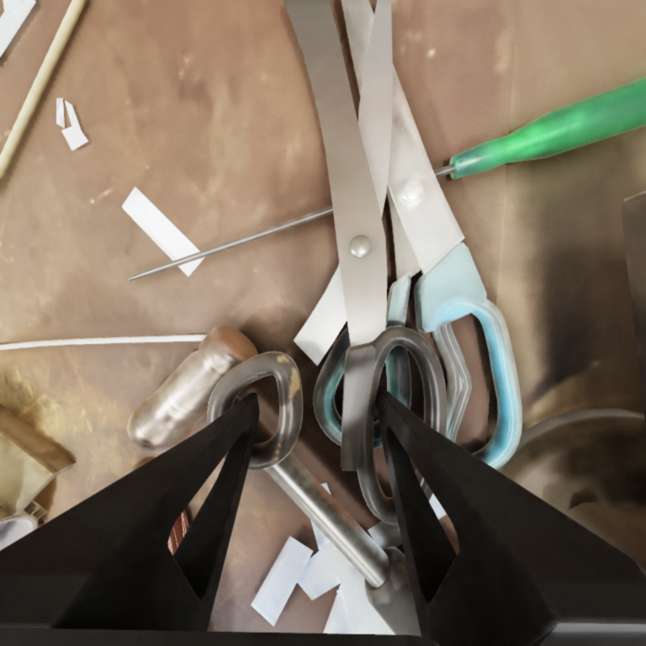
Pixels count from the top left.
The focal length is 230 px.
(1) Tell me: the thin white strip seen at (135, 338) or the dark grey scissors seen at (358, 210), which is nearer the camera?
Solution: The dark grey scissors
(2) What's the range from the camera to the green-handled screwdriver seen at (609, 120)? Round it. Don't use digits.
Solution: Nine centimetres
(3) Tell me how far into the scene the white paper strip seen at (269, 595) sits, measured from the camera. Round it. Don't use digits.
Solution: Fourteen centimetres
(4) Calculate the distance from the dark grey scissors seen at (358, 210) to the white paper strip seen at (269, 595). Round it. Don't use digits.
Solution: Twenty-two centimetres
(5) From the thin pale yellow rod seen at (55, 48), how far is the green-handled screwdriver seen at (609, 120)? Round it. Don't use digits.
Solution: Twenty-nine centimetres
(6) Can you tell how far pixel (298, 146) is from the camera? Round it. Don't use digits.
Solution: Twelve centimetres
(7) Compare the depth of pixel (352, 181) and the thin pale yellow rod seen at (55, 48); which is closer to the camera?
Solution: Pixel (352, 181)
